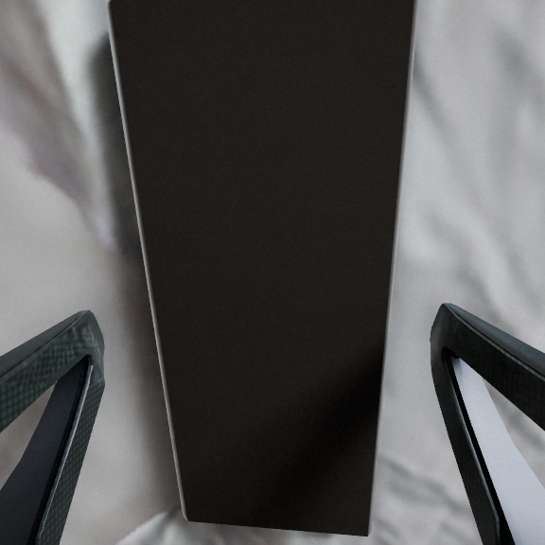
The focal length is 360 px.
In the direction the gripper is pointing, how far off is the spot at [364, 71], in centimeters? Looks like 3 centimeters.
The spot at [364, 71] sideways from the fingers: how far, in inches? Roughly 1 inch to the right.
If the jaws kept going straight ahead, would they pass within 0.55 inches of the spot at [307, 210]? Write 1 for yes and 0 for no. 0
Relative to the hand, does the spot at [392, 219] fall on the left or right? I'd say right.
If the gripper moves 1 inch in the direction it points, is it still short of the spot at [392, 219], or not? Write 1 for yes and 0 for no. 0
